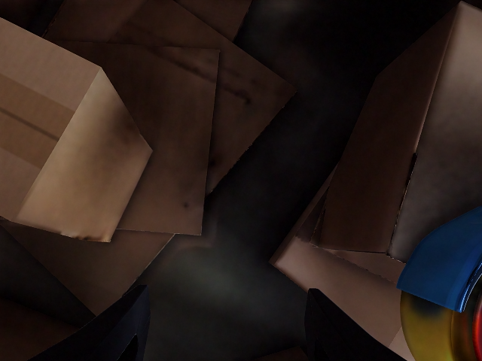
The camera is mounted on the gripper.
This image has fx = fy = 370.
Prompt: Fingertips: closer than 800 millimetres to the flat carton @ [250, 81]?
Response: Yes

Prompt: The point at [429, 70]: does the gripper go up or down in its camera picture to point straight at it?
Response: Up

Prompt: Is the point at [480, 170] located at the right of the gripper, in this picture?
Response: Yes

